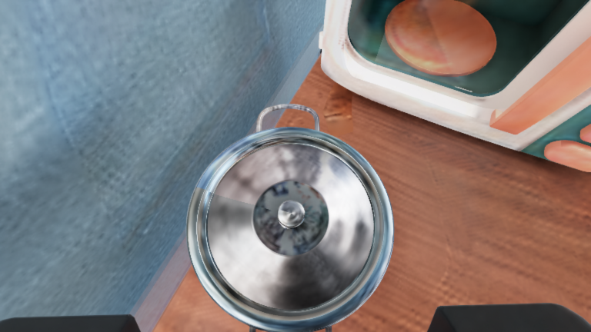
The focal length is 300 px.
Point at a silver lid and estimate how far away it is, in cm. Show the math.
Position in the image: (321, 207)
Endpoints: (186, 229), (393, 229)
Span in the image = 393 - 186 = 207 px
Physical span ≈ 9.8 cm
Depth = focal length × physical span / span in the image = 300 × 9.8 / 207 = 14.2 cm
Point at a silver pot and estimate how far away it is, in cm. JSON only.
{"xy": [265, 110], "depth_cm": 17.2}
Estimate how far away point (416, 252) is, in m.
0.192
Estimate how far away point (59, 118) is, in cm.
17.0
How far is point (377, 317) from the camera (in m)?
0.177
